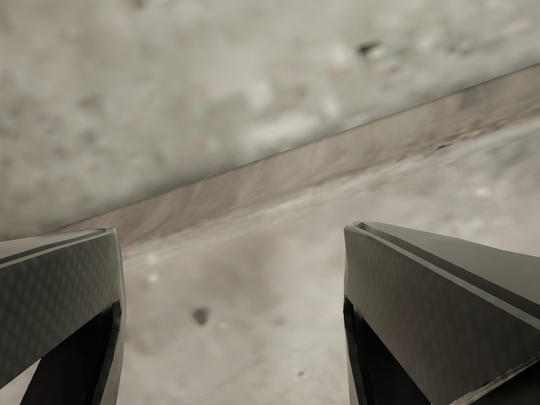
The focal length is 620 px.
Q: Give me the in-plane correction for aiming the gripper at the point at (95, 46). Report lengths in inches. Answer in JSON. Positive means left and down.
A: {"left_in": 1.5, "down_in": -0.8}
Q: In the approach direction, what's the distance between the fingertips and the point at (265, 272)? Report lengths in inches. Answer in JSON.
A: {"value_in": 1.6}
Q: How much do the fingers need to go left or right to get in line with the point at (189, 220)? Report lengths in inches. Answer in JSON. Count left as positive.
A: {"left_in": 0.5}
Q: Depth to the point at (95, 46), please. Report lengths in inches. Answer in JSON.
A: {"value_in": 6.0}
